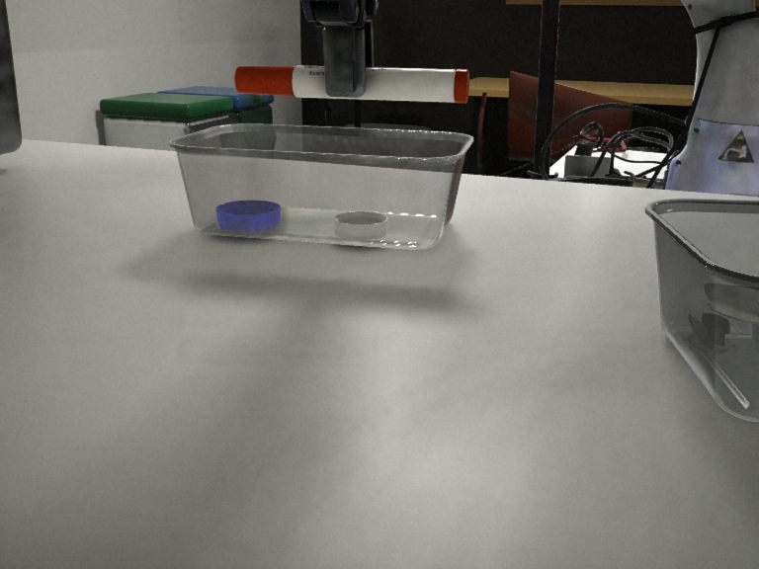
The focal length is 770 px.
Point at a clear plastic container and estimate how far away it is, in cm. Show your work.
Pixel: (422, 175)
Edges: (182, 180), (457, 191)
Size in pixels = √((457 - 182)² + (191 - 180)²) = 275 px
True size ≈ 15.6 cm
Depth = focal length · true size / size in pixels = 770 · 15.6 / 275 = 43.7 cm
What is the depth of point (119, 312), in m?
0.34
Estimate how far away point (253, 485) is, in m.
0.21
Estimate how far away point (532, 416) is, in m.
0.25
